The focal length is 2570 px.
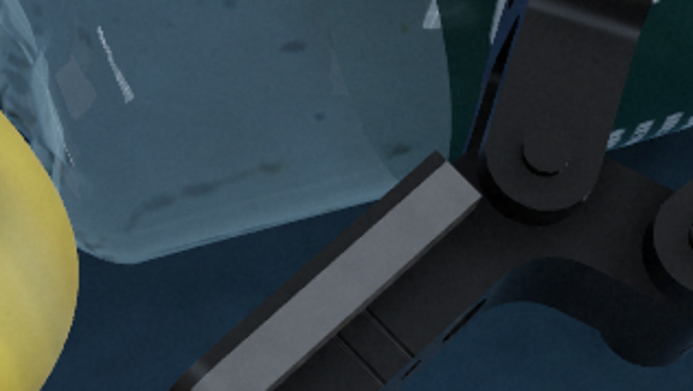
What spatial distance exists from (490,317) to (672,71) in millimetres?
59

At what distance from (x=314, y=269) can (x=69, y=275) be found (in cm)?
2.4

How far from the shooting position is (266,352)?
0.248m

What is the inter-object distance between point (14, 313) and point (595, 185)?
0.205ft

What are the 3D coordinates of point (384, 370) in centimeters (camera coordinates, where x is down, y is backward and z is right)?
(1.7, -25.4, 0.4)

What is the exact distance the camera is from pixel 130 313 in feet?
1.432

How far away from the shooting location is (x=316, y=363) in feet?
0.829

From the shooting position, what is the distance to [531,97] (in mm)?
262

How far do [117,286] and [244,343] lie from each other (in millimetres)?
192

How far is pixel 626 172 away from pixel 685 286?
0.015m

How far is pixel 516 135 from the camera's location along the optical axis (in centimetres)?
26.0

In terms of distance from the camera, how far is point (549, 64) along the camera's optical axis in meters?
0.263

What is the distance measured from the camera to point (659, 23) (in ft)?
1.340

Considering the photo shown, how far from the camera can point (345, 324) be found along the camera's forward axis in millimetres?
254

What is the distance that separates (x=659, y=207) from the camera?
10.43 inches

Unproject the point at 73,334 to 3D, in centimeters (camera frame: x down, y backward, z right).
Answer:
(2.4, -43.3, -4.6)

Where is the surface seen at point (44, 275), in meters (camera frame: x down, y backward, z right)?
(0.008, -0.246, -0.029)
